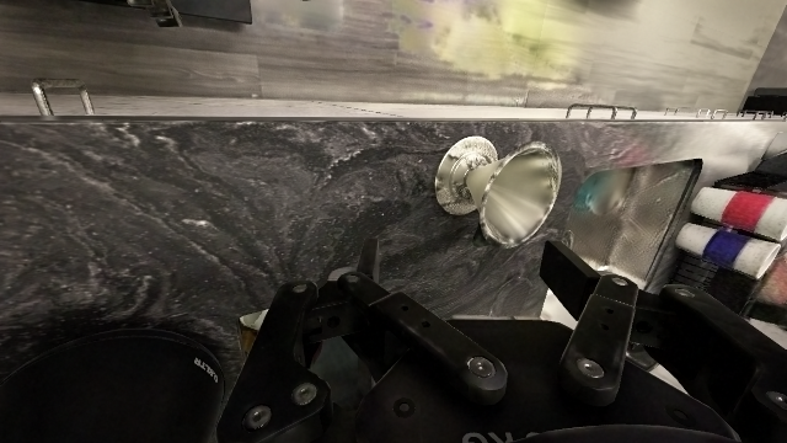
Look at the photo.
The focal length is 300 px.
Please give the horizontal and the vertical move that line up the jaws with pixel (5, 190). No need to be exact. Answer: left by 28 cm; up by 3 cm
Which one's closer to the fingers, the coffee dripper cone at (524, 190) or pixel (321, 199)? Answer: pixel (321, 199)
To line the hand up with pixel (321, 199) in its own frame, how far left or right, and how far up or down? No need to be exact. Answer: left by 11 cm; down by 1 cm
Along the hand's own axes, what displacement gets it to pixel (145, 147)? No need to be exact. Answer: left by 21 cm; up by 5 cm; forward by 5 cm
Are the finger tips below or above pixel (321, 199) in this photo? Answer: below
